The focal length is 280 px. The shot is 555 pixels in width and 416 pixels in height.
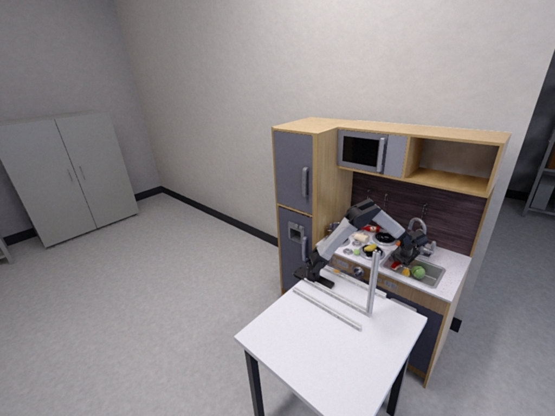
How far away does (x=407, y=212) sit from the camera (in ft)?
5.10

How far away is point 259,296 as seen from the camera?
81.87 inches

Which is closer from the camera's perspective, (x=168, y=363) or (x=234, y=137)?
(x=168, y=363)

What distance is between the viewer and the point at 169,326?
73.68 inches

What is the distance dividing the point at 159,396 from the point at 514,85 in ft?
7.25

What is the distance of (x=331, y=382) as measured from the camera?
897 mm

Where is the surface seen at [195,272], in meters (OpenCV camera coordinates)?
(-0.691, 0.544, 2.372)

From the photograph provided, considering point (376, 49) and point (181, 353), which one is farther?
point (181, 353)

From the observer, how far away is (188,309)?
2005mm

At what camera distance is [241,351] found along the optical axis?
1.68 metres

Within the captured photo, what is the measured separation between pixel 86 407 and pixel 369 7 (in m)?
2.49

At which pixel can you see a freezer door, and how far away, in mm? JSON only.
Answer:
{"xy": [291, 149], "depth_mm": 1457}

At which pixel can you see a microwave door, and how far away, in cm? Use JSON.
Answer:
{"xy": [357, 150], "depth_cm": 140.3}

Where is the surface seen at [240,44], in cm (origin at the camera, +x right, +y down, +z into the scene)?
(-26.8, -120.3, 205.5)

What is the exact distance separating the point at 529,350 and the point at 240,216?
7.673 feet

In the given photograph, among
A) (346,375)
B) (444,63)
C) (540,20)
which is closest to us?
(346,375)

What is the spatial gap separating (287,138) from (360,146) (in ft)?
1.21

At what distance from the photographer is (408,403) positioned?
4.526 feet

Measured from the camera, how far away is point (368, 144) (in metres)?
1.35
